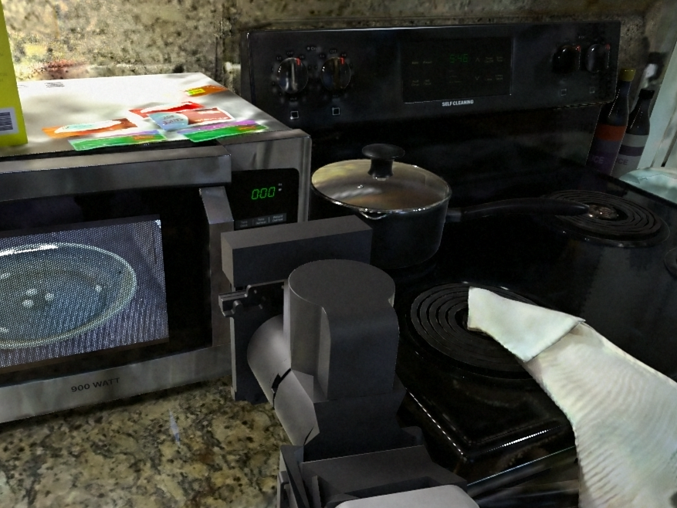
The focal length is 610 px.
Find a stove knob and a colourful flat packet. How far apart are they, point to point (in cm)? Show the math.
Stove knob: pixel (568, 64), depth ≈ 109.4 cm
Colourful flat packet: pixel (116, 137), depth ≈ 59.3 cm
Gap in the image plane ≈ 72.1 cm
Depth gap = 109.4 - 59.3 = 50.1 cm
Distance = √(gap in the image plane² + depth gap²) = √(72.1² + 50.1²) = 87.8 cm
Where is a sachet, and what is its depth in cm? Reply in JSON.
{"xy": [199, 134], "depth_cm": 61.5}
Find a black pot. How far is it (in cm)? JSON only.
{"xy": [414, 229], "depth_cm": 81.2}
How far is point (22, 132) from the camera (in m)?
0.567
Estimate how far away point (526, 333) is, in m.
0.677
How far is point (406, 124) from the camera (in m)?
1.042
